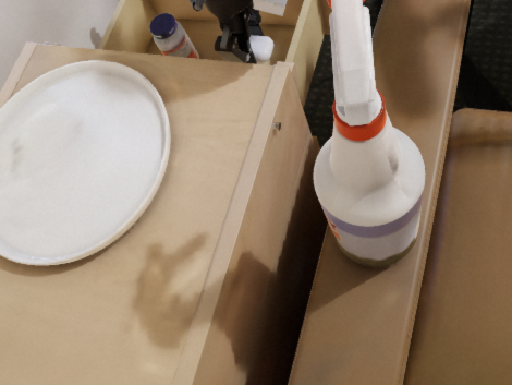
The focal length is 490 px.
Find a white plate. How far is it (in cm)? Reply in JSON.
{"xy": [85, 136], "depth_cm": 59.5}
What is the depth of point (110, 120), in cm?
59.6
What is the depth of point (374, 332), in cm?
47.5
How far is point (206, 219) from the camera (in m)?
0.521
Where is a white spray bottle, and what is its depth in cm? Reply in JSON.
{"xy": [356, 192], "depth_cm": 35.2}
